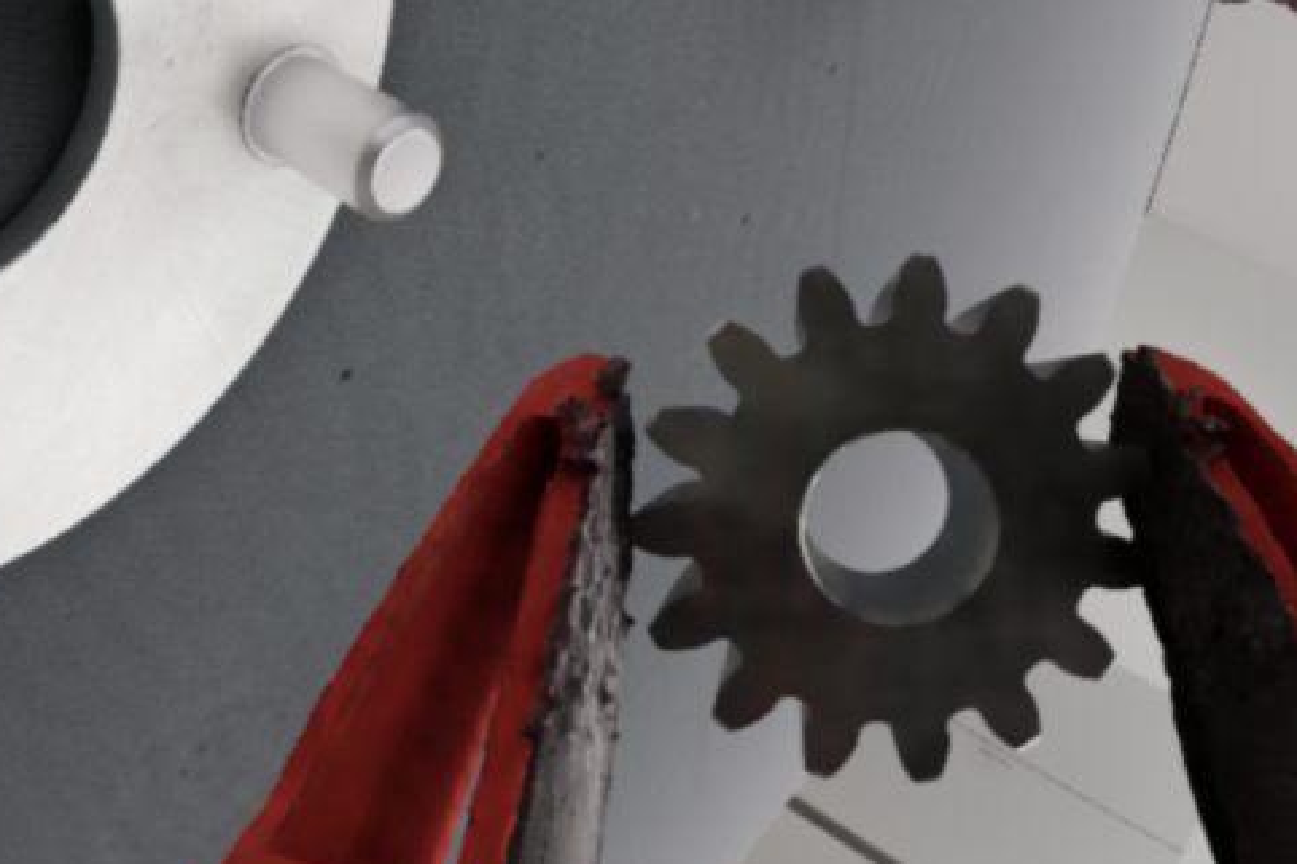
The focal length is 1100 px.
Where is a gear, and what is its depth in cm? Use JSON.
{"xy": [948, 660], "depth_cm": 8.1}
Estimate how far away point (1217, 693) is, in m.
0.070
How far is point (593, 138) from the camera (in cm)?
21.5
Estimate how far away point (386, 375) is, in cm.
19.4
